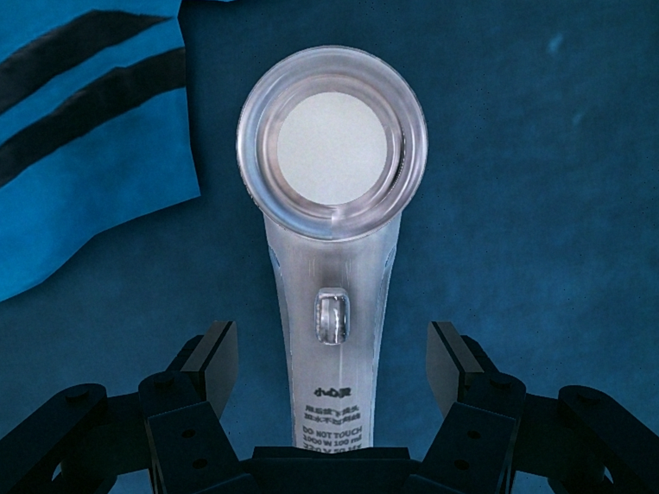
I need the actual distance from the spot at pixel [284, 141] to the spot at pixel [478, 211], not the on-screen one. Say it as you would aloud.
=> one hundred forty-five millimetres
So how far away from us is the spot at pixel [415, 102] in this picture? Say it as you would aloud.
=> one hundred twenty-five millimetres
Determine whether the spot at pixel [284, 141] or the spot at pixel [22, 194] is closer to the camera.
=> the spot at pixel [284, 141]
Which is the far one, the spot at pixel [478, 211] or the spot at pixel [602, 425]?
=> the spot at pixel [478, 211]
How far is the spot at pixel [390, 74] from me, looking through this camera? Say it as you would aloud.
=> one hundred twenty-two millimetres
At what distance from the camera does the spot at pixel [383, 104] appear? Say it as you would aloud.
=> one hundred twenty-two millimetres
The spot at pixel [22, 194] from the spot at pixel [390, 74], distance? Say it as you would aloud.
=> two hundred six millimetres
